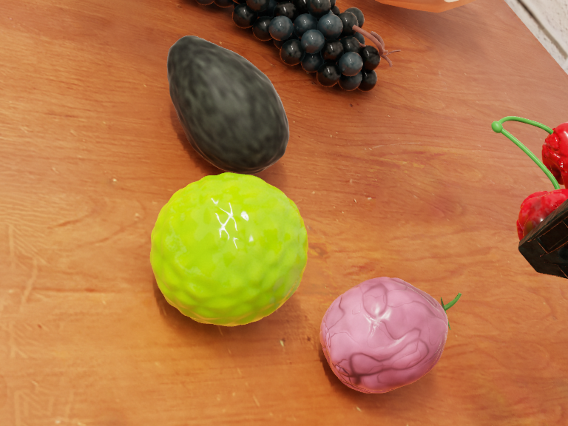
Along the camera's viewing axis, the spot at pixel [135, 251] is 0.339 m out.
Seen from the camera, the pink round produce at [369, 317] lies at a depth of 0.315 m.
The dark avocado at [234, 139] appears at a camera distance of 0.376 m.
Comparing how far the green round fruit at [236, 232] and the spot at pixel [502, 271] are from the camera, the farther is the spot at pixel [502, 271].
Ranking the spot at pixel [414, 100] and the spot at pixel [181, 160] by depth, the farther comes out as the spot at pixel [414, 100].
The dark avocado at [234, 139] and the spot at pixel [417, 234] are 0.158 m apart.
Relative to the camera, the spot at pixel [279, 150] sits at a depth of 0.392 m.
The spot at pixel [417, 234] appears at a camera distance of 0.466 m.
